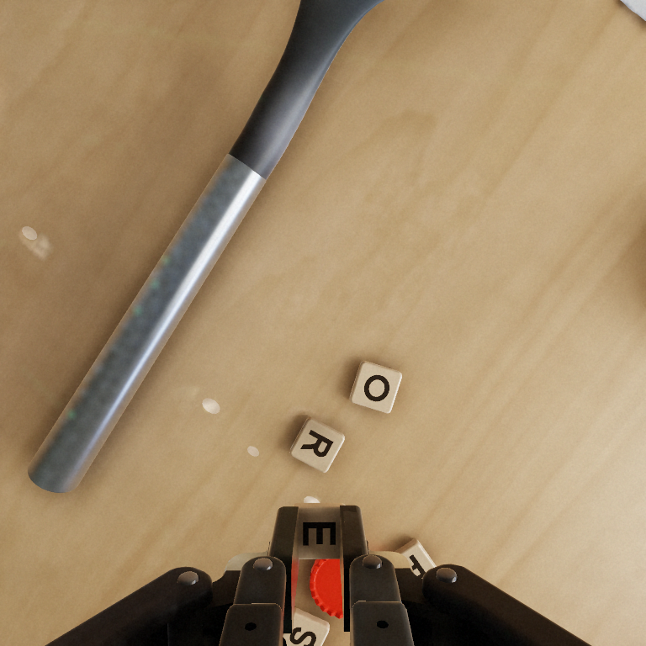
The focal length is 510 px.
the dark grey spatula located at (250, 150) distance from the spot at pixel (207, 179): 36 mm
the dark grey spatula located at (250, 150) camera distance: 193 mm
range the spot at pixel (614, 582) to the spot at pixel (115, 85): 310 mm
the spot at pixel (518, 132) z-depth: 216 mm
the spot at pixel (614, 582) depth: 229 mm
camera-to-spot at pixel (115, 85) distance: 219 mm
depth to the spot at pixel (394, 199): 220 mm
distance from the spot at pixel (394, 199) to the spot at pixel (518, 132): 59 mm
